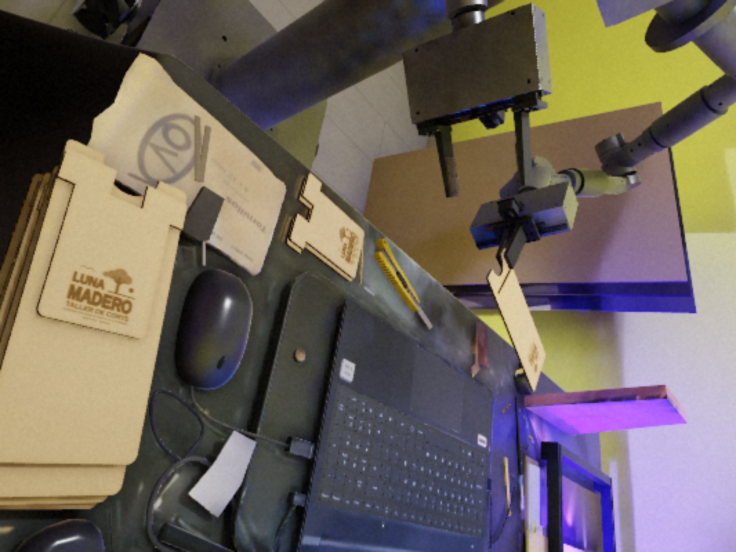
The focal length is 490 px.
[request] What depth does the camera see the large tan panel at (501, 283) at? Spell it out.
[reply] six hundred ninety-four millimetres
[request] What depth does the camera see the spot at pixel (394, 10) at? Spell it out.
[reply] eight hundred five millimetres
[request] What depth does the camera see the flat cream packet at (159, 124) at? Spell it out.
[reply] three hundred eighty-seven millimetres
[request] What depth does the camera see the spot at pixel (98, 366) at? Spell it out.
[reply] three hundred one millimetres
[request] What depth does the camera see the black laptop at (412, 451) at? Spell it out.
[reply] five hundred seventy millimetres
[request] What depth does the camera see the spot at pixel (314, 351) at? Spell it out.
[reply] four hundred eighty-six millimetres
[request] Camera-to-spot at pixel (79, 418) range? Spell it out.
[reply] two hundred eighty-seven millimetres
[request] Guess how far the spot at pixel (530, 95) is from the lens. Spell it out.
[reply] five hundred seven millimetres
